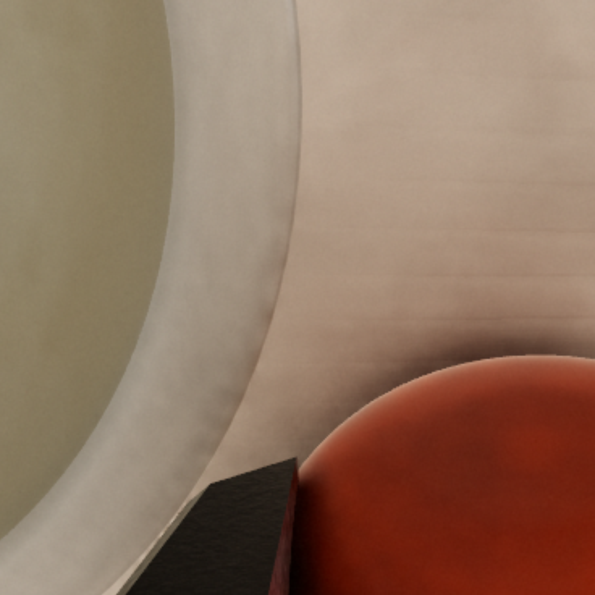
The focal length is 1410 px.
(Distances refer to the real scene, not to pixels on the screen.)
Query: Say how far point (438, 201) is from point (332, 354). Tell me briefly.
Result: Approximately 0.8 inches.
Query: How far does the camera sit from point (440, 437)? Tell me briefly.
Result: Approximately 4.5 inches.
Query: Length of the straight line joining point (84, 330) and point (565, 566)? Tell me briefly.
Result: About 3.2 inches, straight-line.
